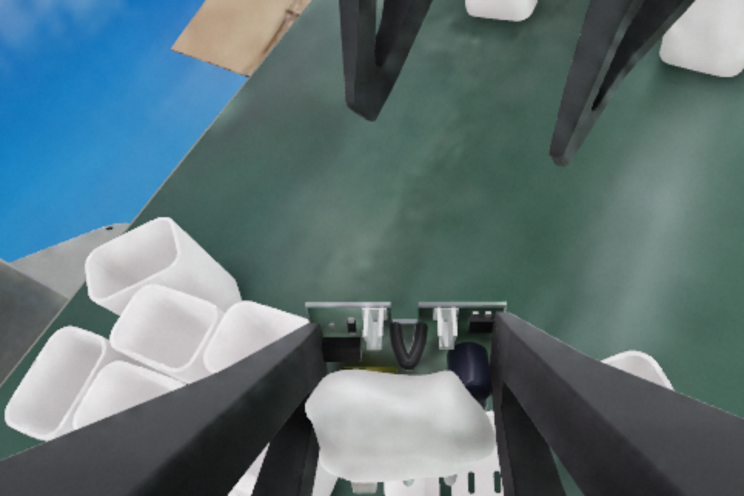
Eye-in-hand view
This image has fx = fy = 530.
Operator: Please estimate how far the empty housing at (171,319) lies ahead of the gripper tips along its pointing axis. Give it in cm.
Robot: 11.0 centimetres
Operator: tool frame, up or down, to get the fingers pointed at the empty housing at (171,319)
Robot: Down
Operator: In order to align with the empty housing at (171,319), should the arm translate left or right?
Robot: Left
